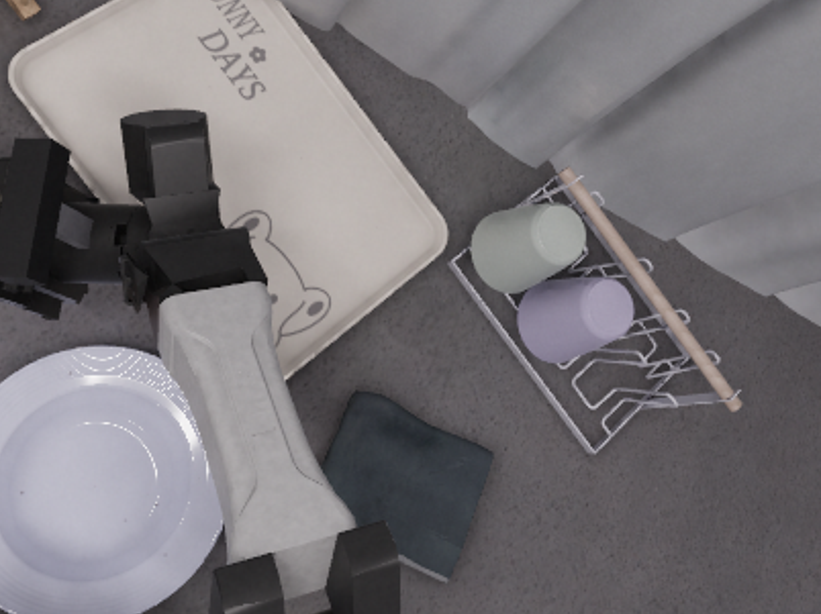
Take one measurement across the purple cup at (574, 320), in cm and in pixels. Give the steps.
Physical size ~ 8.2 cm
Edge pixels: (574, 277), (574, 358)
Size in pixels = 358 - 277 = 81 px
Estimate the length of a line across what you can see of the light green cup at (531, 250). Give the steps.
Physical size ~ 7.8 cm
Edge pixels: (510, 208), (546, 279)
Size in pixels = sqrt((546 - 510)**2 + (279 - 208)**2) = 80 px
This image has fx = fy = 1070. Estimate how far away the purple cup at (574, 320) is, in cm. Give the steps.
Distance = focal length * physical size / size in pixels = 1070 * 8.2 / 81 = 108.3 cm
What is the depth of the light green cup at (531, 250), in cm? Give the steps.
Distance = focal length * physical size / size in pixels = 1070 * 7.8 / 80 = 104.3 cm
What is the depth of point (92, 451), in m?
0.92
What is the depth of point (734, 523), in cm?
117.2
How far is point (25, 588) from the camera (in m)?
0.85
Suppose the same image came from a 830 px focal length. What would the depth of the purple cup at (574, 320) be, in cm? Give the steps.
Distance = focal length * physical size / size in pixels = 830 * 8.2 / 81 = 84.0 cm
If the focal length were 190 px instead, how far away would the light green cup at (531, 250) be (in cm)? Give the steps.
Distance = focal length * physical size / size in pixels = 190 * 7.8 / 80 = 18.5 cm
